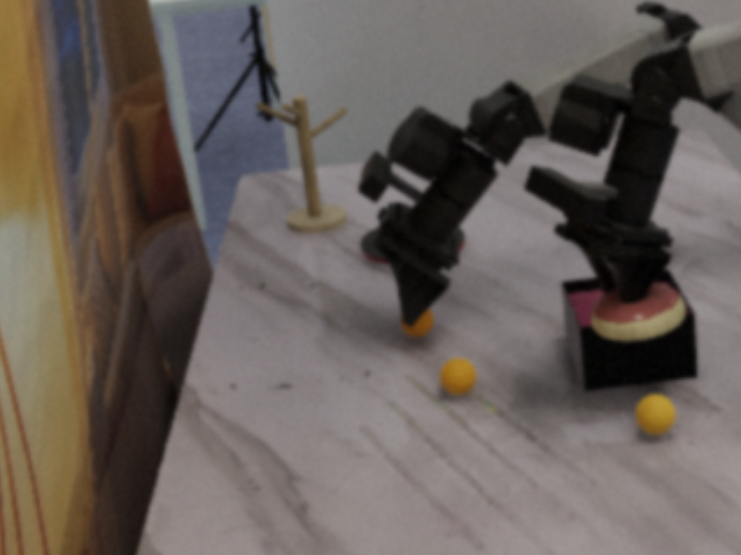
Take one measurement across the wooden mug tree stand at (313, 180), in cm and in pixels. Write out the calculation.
Real span: about 20.5 cm
Edge pixels: (299, 95), (323, 232)
Span in pixels = sqrt((323 - 299)^2 + (232 - 95)^2) = 139 px
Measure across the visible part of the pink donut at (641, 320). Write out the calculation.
Real span: about 9.5 cm
Edge pixels: (592, 319), (684, 308)
Span in pixels = sqrt((684 - 592)^2 + (319 - 308)^2) = 93 px
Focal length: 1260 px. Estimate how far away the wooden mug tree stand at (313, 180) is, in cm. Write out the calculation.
Depth = focal length * real span / span in pixels = 1260 * 20.5 / 139 = 185.8 cm
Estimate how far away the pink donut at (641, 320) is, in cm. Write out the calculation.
Depth = focal length * real span / span in pixels = 1260 * 9.5 / 93 = 128.7 cm
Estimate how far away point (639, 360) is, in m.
1.36
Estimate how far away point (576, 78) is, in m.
1.26
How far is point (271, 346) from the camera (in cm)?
153.1
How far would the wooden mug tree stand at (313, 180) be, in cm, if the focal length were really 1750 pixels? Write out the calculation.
Depth = focal length * real span / span in pixels = 1750 * 20.5 / 139 = 258.1 cm
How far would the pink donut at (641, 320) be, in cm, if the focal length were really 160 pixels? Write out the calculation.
Depth = focal length * real span / span in pixels = 160 * 9.5 / 93 = 16.3 cm
